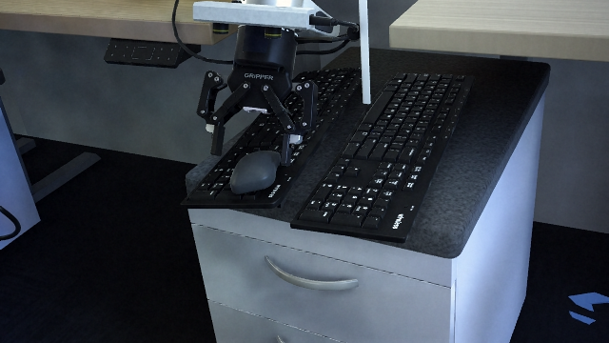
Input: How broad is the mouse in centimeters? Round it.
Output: Roughly 5 cm
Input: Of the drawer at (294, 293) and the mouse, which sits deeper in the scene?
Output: The drawer
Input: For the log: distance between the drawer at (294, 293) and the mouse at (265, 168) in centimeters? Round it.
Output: Roughly 22 cm
